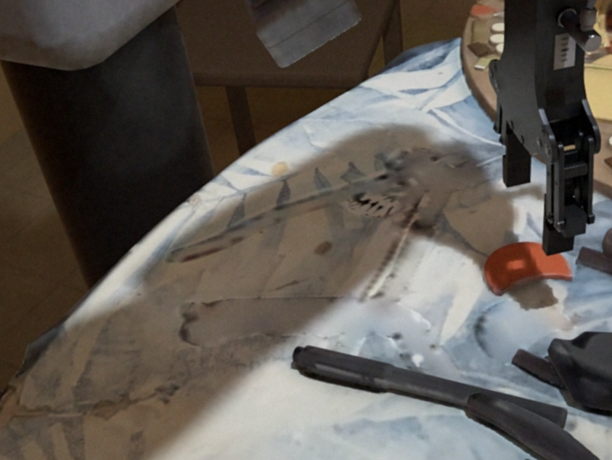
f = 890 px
Input: Give the depth of the point at <526, 12> relative to the camera. In metres, please.
Output: 0.42m
Input: Please report the distance between the lens and the point at <43, 19>. In metres, please.
Output: 0.52m
Input: The point at <210, 2> and the point at <311, 64>: which is further from the camera?
Output: The point at <210, 2>
Input: Find the distance between the point at <115, 136> and the camera. In metres, please.
Output: 0.62m
Input: Camera-to-point at <201, 80> range (metres)?
Output: 1.47m
Input: Compute the depth of the point at <345, 59> in camera coordinates. In metres, please.
Output: 1.43m
